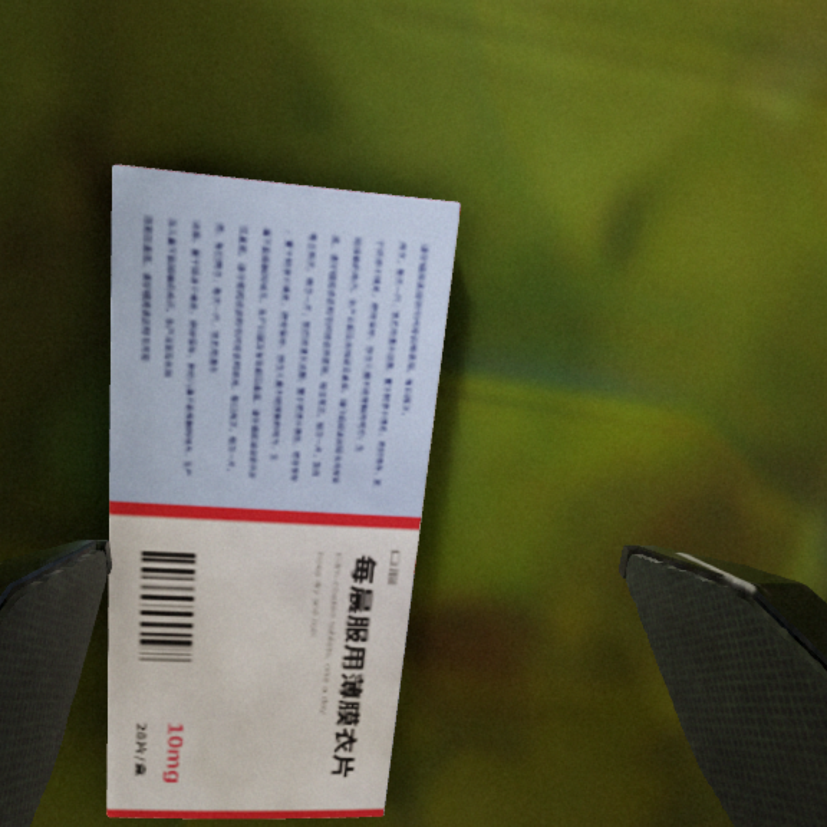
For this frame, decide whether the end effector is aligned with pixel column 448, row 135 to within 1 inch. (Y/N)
N.

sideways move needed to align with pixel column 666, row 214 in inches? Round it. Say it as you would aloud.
Right three inches.

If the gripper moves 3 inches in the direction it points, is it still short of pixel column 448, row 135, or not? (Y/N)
N.

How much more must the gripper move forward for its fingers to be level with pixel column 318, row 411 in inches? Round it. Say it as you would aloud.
One inch.

